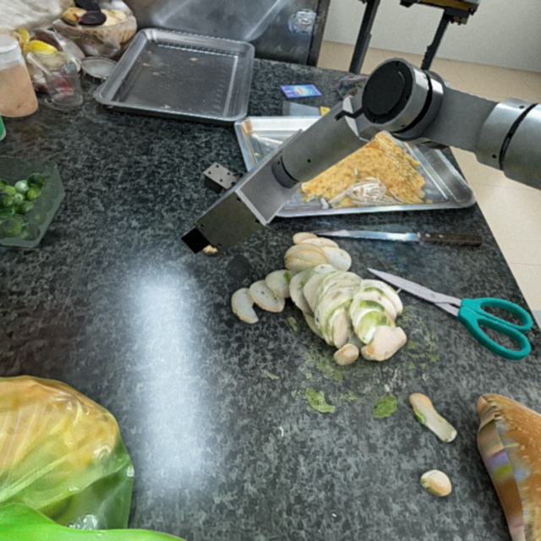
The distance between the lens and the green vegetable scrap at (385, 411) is 43.7 centimeters.
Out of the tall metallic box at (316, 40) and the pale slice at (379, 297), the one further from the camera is the tall metallic box.
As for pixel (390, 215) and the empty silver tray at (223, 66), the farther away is the empty silver tray at (223, 66).
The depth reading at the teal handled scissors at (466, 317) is 52.3 centimeters.
